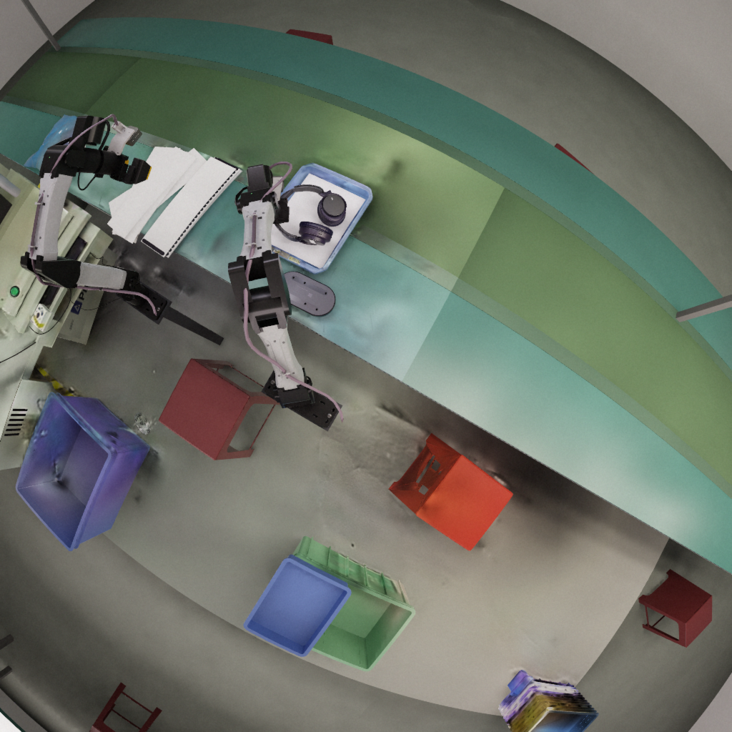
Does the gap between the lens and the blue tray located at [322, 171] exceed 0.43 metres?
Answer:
yes
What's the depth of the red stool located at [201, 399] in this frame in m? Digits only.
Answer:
1.238
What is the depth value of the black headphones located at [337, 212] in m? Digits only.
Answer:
0.959
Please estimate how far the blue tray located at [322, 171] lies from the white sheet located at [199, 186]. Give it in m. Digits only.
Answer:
0.410
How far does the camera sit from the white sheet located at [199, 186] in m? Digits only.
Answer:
1.016
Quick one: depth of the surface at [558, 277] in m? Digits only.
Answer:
1.058
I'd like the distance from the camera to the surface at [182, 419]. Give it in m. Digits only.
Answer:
1.227
